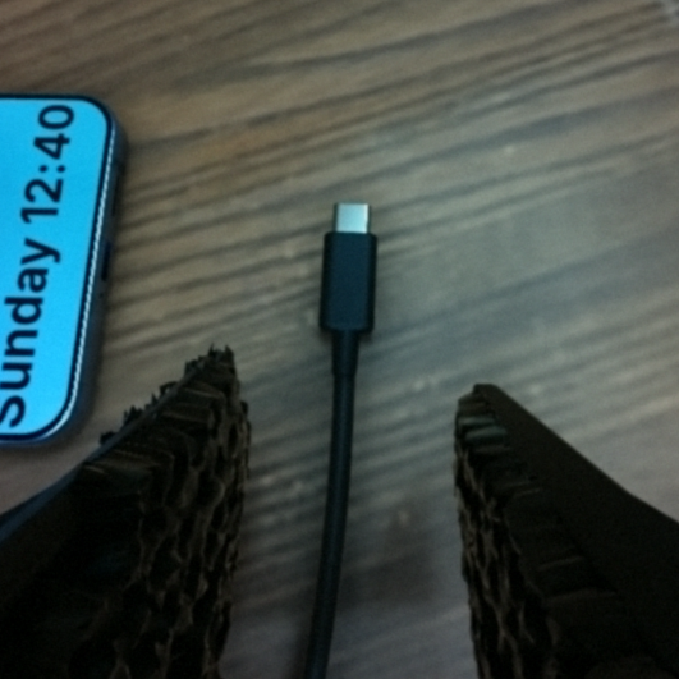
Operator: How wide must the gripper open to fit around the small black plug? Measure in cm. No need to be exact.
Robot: 1 cm.
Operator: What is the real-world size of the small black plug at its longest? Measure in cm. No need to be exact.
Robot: 4 cm.
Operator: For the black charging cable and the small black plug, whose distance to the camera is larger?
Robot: The small black plug.
